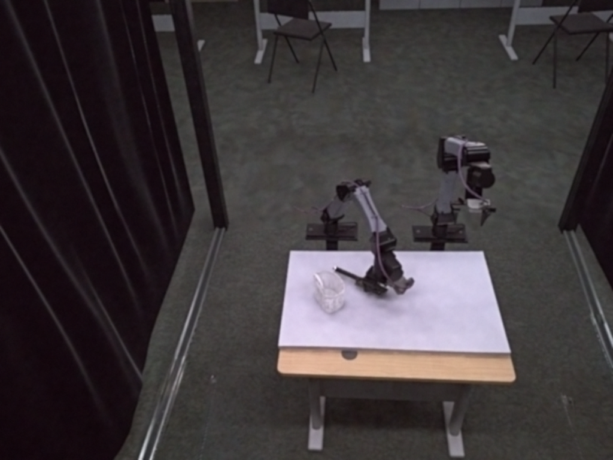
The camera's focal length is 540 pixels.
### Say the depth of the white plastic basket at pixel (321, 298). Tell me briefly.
2.01 m.

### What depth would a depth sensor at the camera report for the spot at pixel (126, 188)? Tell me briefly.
2.37 m, roughly.

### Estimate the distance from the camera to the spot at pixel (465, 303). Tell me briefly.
2.02 m, roughly.

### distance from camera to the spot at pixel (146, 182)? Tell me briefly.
Maybe 2.64 m.

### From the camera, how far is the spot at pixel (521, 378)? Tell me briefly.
Its depth is about 2.49 m.

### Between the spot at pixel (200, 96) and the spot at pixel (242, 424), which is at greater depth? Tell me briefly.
I'd go with the spot at pixel (200, 96).

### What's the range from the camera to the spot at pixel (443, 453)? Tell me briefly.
Depth: 2.23 m.

